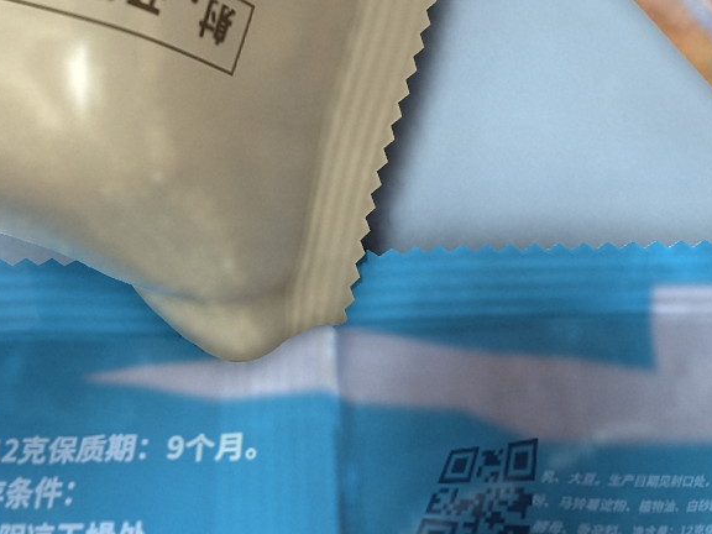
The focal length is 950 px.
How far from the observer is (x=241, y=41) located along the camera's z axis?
0.092m

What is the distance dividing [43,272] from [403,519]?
1.94 inches

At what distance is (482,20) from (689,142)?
35mm

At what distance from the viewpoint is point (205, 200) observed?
0.090 m

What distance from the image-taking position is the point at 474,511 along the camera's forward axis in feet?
0.301

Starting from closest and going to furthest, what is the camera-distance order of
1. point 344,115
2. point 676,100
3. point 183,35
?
point 183,35
point 344,115
point 676,100

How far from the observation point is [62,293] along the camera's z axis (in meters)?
0.107

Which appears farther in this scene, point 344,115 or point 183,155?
point 344,115

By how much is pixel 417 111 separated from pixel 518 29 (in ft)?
0.061

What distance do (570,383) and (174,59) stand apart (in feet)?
0.172

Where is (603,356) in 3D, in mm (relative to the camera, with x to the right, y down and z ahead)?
(27, 10, 105)

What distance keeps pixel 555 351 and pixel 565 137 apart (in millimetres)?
44

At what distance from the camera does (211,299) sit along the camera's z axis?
0.320 feet

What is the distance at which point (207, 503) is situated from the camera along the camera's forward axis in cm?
8.9

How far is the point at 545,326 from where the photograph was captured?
109mm

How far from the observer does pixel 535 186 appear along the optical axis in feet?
0.452

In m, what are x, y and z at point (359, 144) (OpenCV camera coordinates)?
(0.000, -0.014, 0.110)

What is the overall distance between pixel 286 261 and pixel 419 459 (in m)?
0.026

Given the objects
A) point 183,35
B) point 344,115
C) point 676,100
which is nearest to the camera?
point 183,35

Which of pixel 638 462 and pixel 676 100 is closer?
pixel 638 462

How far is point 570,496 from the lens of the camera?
0.311 ft

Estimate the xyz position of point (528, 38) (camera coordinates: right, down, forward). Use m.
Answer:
(0.025, -0.033, 0.136)

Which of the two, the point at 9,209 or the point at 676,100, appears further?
the point at 676,100
